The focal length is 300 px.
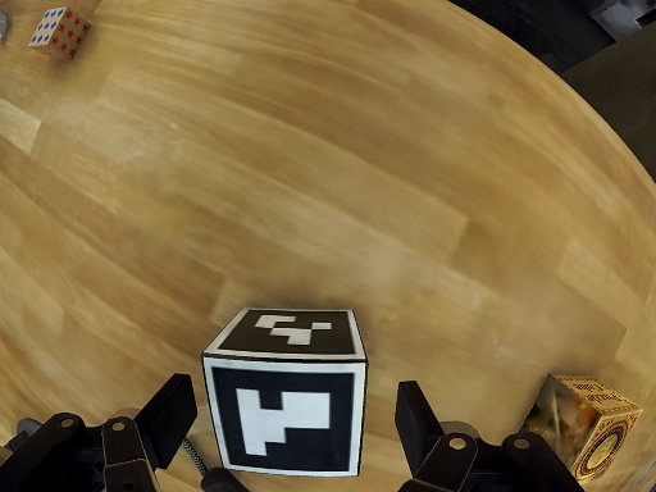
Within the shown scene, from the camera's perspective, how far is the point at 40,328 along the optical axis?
0.492ft

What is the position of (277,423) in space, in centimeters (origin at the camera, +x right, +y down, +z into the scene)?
(-1.8, 6.3, 9.4)

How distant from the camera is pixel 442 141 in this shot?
0.461 feet

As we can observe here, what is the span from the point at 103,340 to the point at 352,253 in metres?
0.165

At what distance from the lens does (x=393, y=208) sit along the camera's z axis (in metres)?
0.144

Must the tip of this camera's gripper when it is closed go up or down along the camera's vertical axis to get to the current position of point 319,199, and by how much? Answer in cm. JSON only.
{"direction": "up", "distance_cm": 8.4}

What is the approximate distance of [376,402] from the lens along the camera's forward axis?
154 mm

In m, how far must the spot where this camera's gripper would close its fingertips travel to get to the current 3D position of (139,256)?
0.108

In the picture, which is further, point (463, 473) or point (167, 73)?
point (167, 73)

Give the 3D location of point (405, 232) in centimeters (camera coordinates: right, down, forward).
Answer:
(3.8, -0.7, 14.5)

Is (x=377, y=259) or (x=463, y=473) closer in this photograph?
(x=463, y=473)

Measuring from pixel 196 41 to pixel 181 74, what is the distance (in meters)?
0.022

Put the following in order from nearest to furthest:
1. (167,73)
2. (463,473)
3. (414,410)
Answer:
(463,473)
(414,410)
(167,73)

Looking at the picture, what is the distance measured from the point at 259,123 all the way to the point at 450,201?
0.103 meters

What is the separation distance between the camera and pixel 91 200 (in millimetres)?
142

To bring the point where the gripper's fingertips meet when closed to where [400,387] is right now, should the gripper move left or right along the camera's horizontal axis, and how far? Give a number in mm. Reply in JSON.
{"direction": "right", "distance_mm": 42}

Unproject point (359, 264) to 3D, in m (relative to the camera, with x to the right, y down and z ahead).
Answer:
(0.015, 0.009, 0.146)

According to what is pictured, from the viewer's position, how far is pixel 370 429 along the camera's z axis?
15.6 centimetres

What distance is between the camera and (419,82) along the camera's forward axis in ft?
0.451

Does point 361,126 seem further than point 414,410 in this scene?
Yes

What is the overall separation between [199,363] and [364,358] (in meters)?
0.106

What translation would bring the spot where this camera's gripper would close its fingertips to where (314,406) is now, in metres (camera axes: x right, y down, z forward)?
(0.010, -0.007, -0.029)

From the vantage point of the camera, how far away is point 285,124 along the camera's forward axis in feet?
0.458

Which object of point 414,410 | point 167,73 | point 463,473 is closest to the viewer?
point 463,473

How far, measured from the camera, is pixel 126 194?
0.466 ft

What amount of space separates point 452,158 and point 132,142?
6.82 inches

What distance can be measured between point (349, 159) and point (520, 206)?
9.8 centimetres
